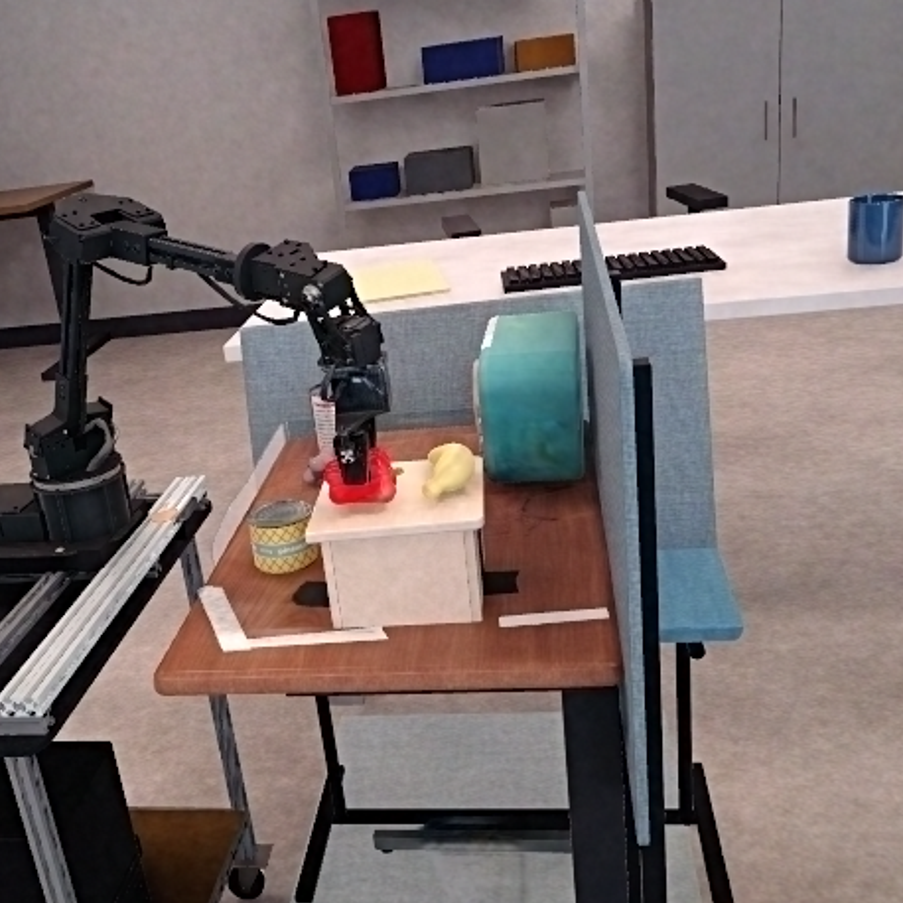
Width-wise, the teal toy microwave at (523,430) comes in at 12 cm.
